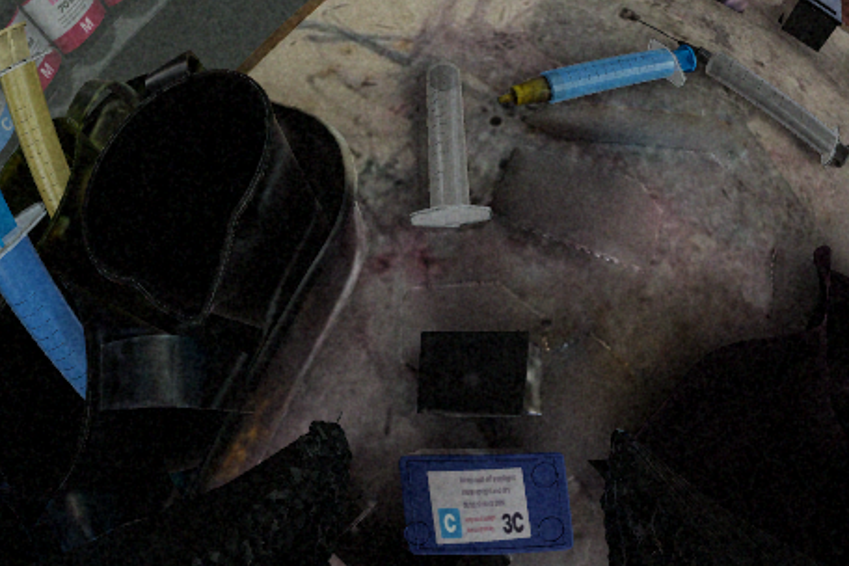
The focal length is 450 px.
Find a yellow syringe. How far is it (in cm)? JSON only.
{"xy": [30, 131], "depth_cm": 9.2}
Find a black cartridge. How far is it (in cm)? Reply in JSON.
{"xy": [509, 362], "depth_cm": 13.1}
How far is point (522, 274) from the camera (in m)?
0.168
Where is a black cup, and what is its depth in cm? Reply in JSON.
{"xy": [224, 162], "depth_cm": 13.8}
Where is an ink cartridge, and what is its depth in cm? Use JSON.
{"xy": [503, 481], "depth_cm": 11.0}
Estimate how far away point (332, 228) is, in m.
0.121
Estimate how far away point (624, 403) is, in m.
0.155
